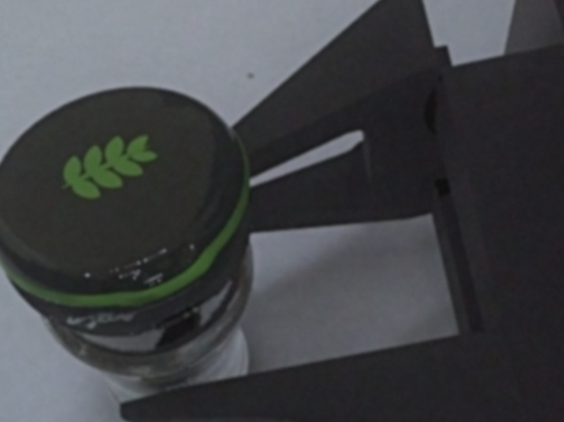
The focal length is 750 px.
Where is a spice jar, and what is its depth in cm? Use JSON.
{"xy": [161, 264], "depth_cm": 10.1}
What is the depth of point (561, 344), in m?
0.12
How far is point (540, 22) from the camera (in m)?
0.15
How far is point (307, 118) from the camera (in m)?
0.14
